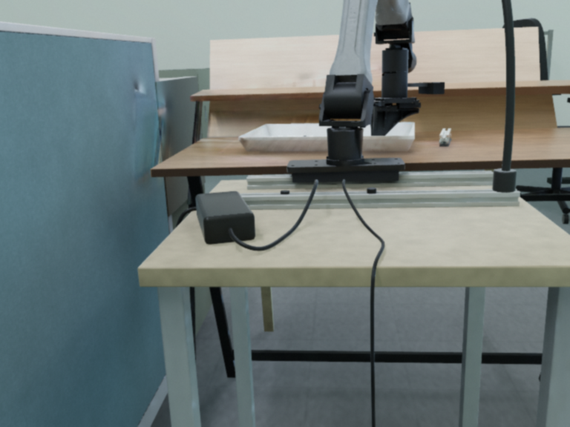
If you measured from the camera, would point (528, 39) or the white tray at (287, 137) be closer? -> the white tray at (287, 137)
If you measured from the camera, would point (472, 132) or point (475, 179) be closer? -> point (475, 179)
If you measured from the camera, would point (425, 419) or point (512, 173) be closer? -> point (512, 173)
If you measured from the camera, would point (274, 332) or point (446, 256) be closer? -> point (446, 256)
From the white tray at (287, 137), how far is point (274, 332)? Use feet. -> around 3.3ft
